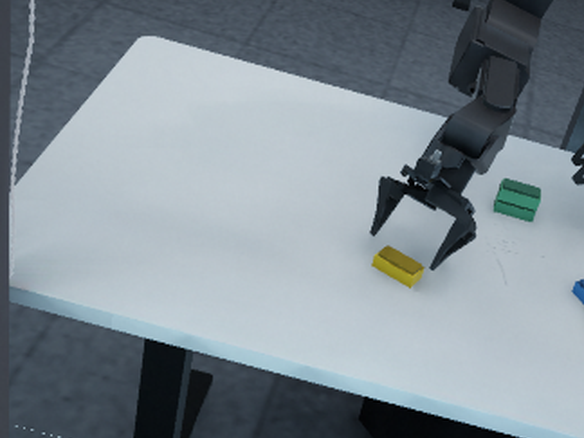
Is the yellow brick at (410, 273) nearer to the point the photo was taken from than the point at (350, 123)? True or false? -> true
Determine the distance from the point at (440, 374) to the yellow brick at (410, 273). Answer in cm. Number only. -> 17
What's the straight distance from the point at (348, 159) over to the point at (303, 116), in cm? Number only. -> 13
Is the point at (419, 292) less than 300 cm away from where the picture was taken? True or false? -> true
Distance of the point at (323, 406) relative to the point at (419, 292), in cm? Number only. -> 89
Nearer to camera: the point at (83, 229), or the point at (348, 159)? -> point at (83, 229)
what depth is the point at (440, 374) at
Answer in cm. Number only. -> 121
